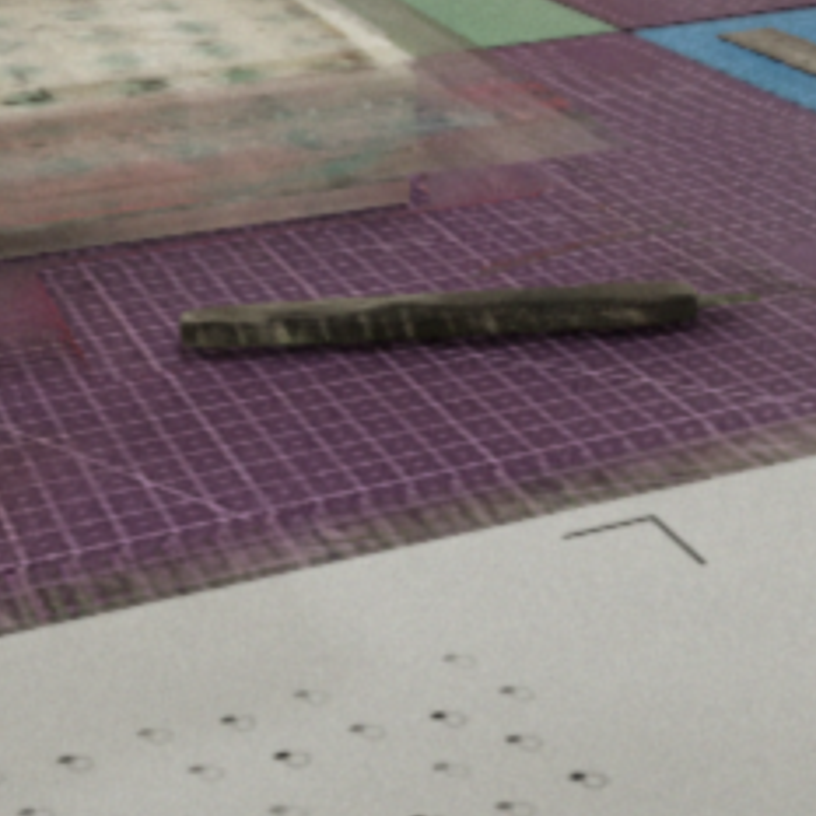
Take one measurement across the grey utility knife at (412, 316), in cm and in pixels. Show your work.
Real span ~ 14.3 cm
Edges: (179, 329), (759, 297)
Span in pixels = sqrt((759 - 179)**2 + (329 - 297)**2) = 581 px
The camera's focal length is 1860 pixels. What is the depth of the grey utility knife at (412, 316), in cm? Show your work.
Depth = focal length * real span / span in pixels = 1860 * 14.3 / 581 = 45.8 cm
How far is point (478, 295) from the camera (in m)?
0.458
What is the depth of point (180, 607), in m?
0.338
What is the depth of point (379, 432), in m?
0.408
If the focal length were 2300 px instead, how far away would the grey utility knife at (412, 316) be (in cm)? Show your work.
Depth = focal length * real span / span in pixels = 2300 * 14.3 / 581 = 56.6 cm
